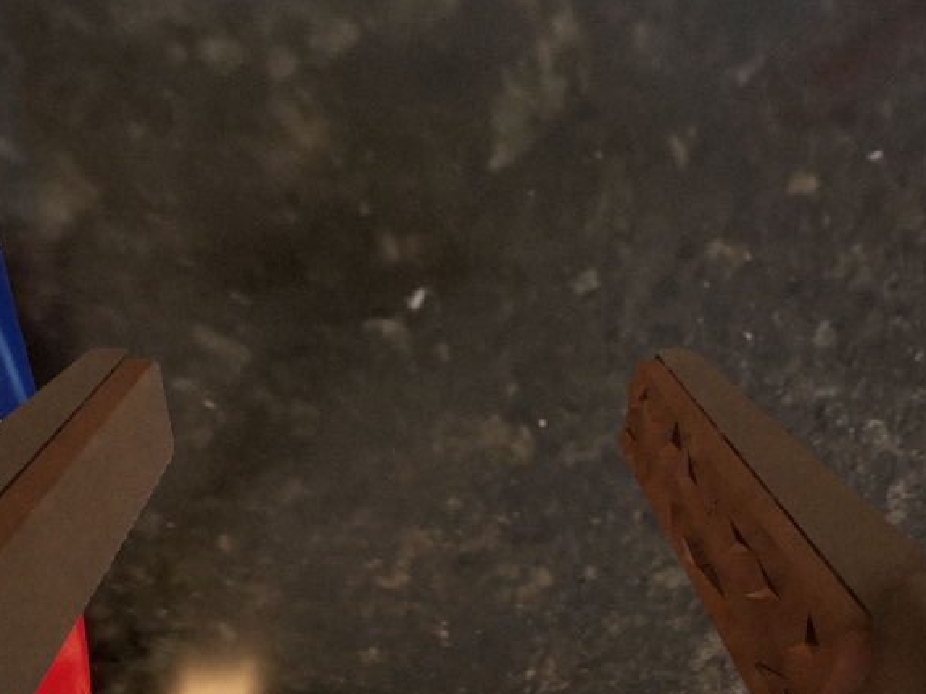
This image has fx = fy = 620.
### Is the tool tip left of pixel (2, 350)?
no

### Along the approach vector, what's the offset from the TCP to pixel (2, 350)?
0.053 m

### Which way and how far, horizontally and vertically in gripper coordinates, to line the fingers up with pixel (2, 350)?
left: 0.080 m, then down: 0.019 m

